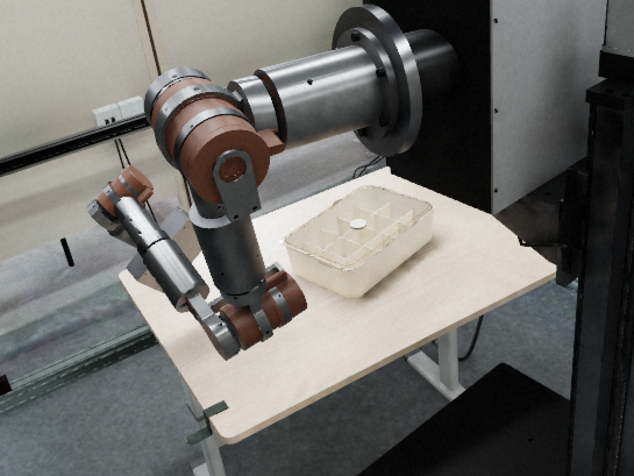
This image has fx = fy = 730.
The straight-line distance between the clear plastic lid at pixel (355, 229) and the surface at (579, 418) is 63.2 centimetres.
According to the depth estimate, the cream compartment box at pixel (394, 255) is 152.1 centimetres from the camera.
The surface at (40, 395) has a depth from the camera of 226.4 centimetres.
